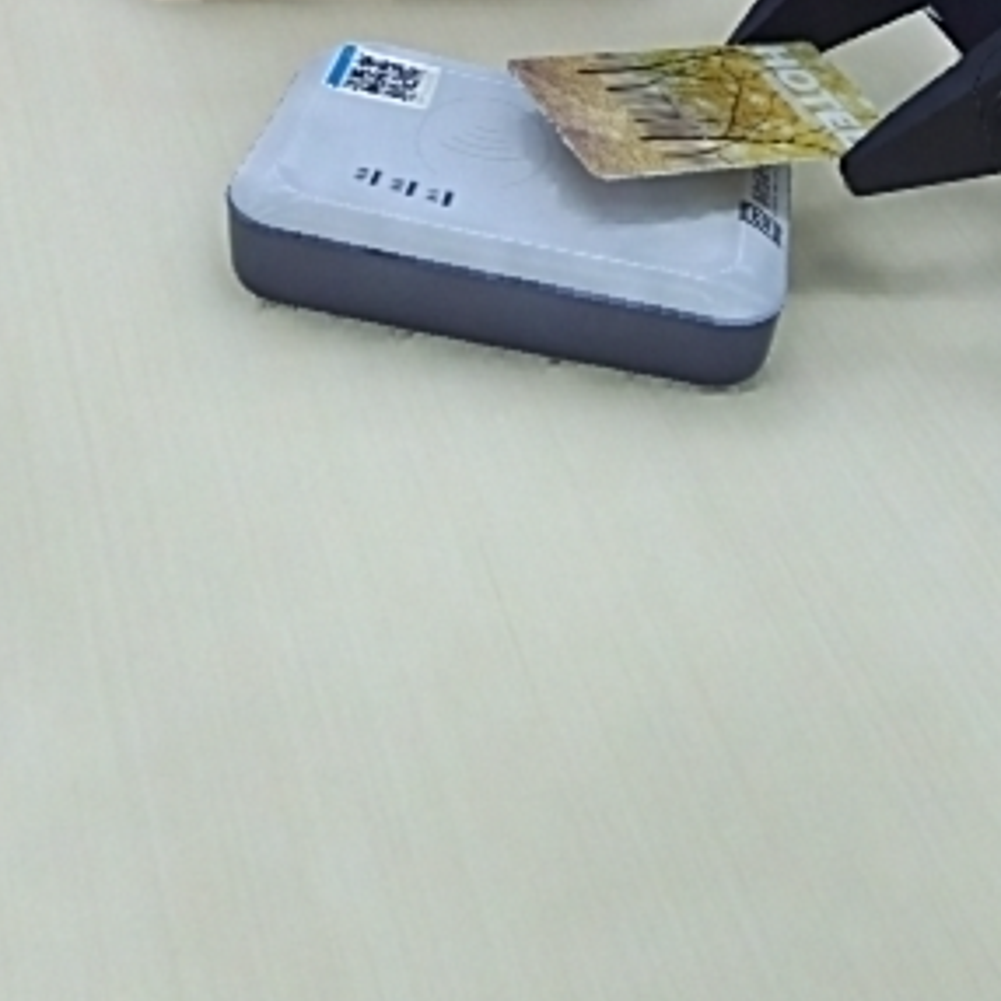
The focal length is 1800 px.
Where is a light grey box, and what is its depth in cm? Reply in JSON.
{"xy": [411, 180], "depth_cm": 41.0}
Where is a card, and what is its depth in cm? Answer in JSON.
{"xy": [680, 96], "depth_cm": 43.0}
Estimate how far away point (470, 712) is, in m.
0.34
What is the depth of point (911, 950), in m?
0.31
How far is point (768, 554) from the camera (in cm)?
38.0
